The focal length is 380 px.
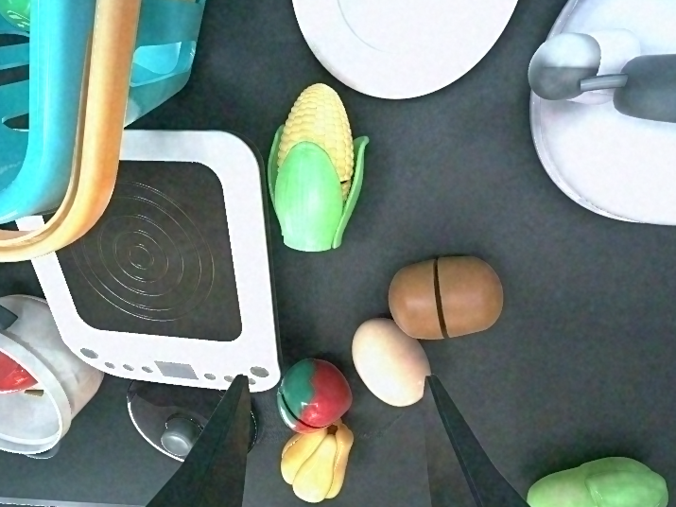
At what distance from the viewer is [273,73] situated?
199 millimetres

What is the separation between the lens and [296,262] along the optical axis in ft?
0.805

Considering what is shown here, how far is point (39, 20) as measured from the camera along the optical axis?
0.078 m

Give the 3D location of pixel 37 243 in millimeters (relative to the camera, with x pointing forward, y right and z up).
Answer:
(111, -89, 3)

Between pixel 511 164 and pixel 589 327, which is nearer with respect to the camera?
pixel 511 164

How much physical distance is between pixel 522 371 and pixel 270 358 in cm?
16.7

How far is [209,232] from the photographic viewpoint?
8.05 inches

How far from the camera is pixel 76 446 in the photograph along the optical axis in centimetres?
37.2

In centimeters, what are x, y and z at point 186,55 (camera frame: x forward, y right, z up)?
(19.7, -7.9, 10.3)

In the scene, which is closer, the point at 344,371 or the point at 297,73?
the point at 297,73

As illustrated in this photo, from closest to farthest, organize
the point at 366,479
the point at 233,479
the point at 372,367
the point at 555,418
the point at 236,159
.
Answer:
the point at 233,479, the point at 236,159, the point at 372,367, the point at 555,418, the point at 366,479

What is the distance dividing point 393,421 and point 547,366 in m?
0.117

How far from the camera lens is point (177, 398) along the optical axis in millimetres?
292

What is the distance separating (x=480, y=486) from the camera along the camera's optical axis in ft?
0.232

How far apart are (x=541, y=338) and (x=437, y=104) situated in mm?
158

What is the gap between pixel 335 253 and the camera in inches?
9.38

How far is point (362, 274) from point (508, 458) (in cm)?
18.9
